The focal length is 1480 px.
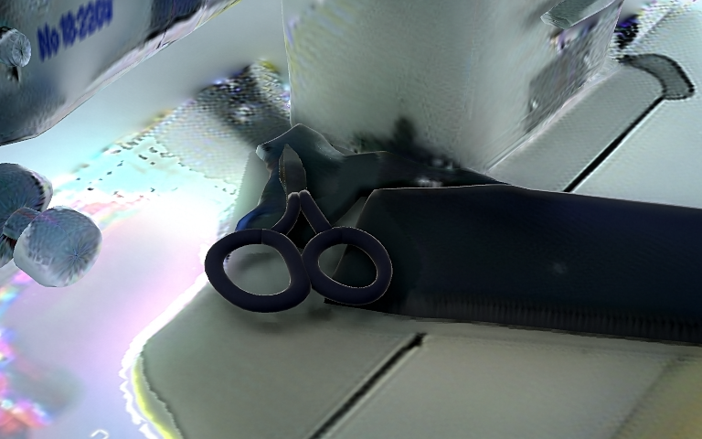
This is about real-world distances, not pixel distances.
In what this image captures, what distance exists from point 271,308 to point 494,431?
9.9 cm

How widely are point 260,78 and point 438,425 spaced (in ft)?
0.832

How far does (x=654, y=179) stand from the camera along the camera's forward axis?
0.673 meters

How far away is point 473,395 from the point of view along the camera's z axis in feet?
1.814

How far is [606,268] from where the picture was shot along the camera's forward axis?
0.604m

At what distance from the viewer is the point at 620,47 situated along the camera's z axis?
772mm

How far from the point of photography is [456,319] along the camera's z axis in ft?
1.929

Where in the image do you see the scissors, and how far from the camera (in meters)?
[300, 281], 0.579 meters

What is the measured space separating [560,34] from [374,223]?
136mm

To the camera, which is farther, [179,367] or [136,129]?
[136,129]

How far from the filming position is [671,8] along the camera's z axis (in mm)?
809

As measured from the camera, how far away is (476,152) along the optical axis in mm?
660

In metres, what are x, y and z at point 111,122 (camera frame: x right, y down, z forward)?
(-0.112, -0.046, 0.695)

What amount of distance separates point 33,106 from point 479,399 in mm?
217

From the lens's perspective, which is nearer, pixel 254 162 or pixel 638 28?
pixel 254 162

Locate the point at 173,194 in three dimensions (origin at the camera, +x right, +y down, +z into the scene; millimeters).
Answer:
(-78, -11, 650)

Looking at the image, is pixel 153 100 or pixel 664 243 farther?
pixel 153 100

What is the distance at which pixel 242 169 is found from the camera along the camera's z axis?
66.7 centimetres
